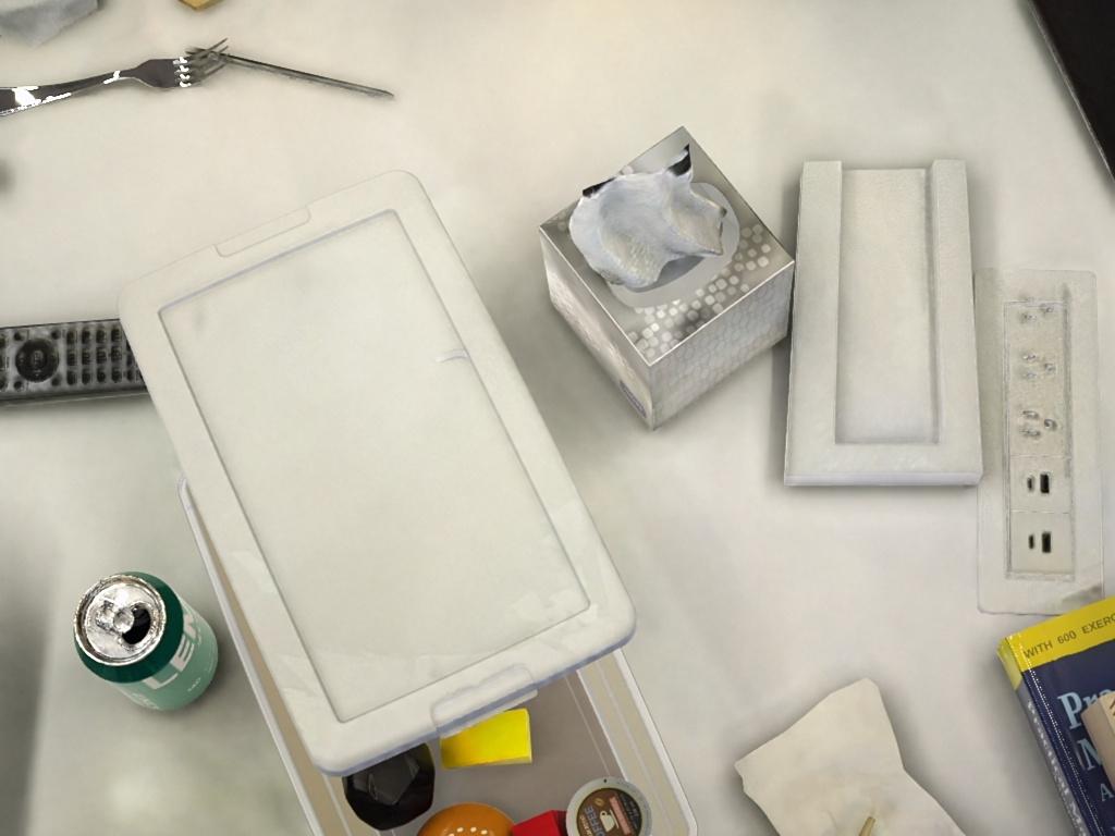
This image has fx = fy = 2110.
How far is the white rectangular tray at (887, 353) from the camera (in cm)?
133.3
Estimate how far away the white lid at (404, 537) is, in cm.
131.0
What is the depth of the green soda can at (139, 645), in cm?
122.5
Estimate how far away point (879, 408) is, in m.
1.342
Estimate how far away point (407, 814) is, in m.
1.258
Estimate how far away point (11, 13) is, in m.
1.450
